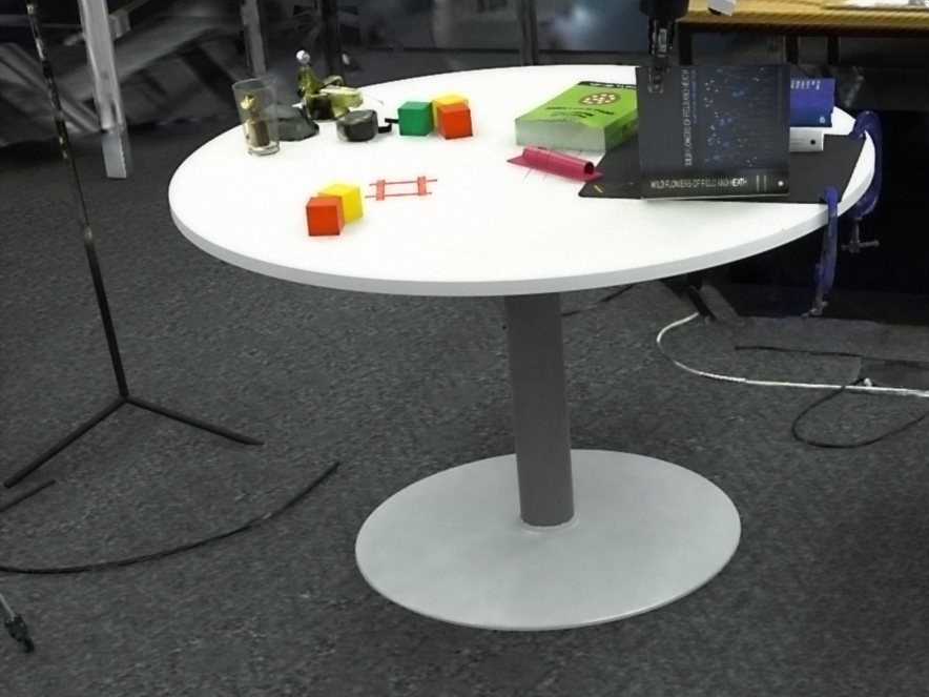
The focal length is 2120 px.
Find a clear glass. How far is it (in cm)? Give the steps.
Location: (256, 128)
Opposite edges: (253, 78), (259, 155)
Size in pixels = sqrt((259 - 253)**2 + (155 - 78)**2) = 77 px
Actual size ~ 13.5 cm
Depth = focal length * actual size / size in pixels = 2120 * 13.5 / 77 = 371.7 cm
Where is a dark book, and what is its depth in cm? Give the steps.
Location: (683, 139)
Opposite edges: (639, 133), (790, 128)
Size in pixels = sqrt((790 - 639)**2 + (133 - 128)**2) = 151 px
Actual size ~ 23.6 cm
Depth = focal length * actual size / size in pixels = 2120 * 23.6 / 151 = 331.3 cm
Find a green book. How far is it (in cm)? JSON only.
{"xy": [596, 113], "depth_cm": 368.3}
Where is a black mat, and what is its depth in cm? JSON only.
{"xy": [839, 148], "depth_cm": 361.1}
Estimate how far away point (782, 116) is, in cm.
329.4
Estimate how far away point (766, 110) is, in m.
3.286
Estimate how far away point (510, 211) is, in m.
3.386
